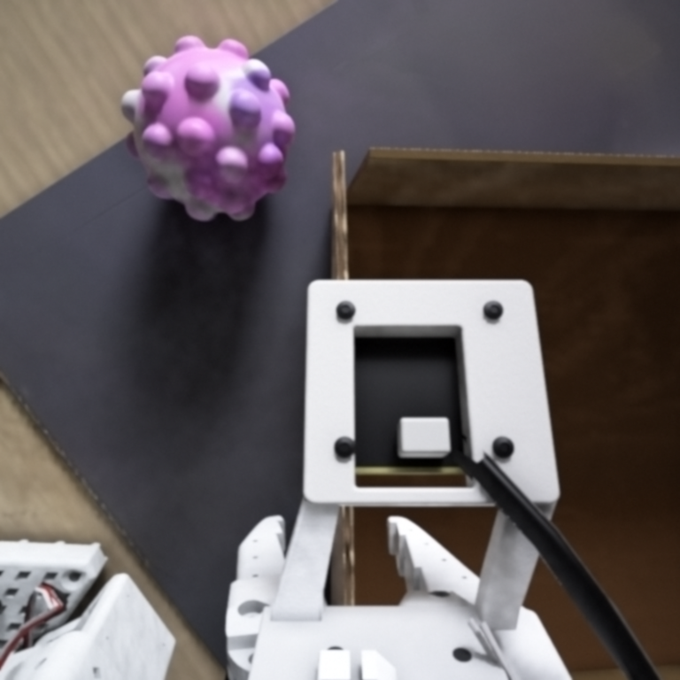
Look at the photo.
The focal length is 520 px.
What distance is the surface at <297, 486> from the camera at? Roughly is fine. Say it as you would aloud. ten inches
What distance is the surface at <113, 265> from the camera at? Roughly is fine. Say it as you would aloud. nine inches
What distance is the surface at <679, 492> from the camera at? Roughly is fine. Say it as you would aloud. ten inches
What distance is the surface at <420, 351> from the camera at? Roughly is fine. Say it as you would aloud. four inches
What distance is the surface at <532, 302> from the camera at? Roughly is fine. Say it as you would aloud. four inches
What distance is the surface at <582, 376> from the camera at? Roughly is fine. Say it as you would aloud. ten inches
